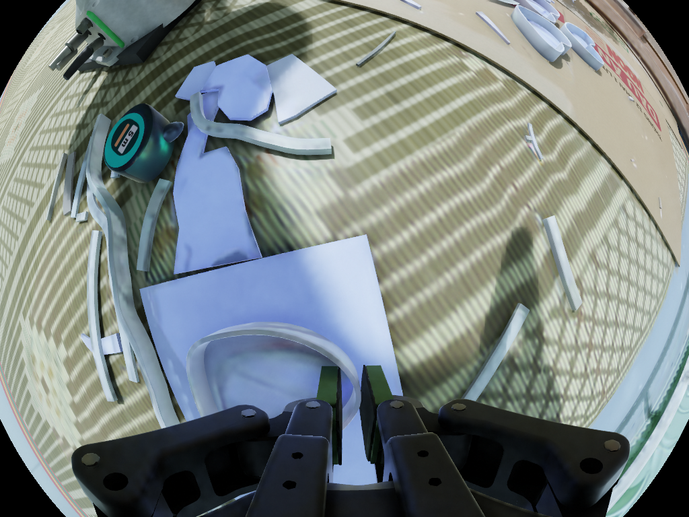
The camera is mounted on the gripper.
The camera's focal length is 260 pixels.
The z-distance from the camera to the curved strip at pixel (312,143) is 15.6cm.
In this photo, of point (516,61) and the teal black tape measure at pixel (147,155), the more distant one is point (516,61).
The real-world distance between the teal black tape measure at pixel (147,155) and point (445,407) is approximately 21.5cm.
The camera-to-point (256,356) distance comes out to 11.6cm.
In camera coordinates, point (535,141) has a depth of 16.3cm.
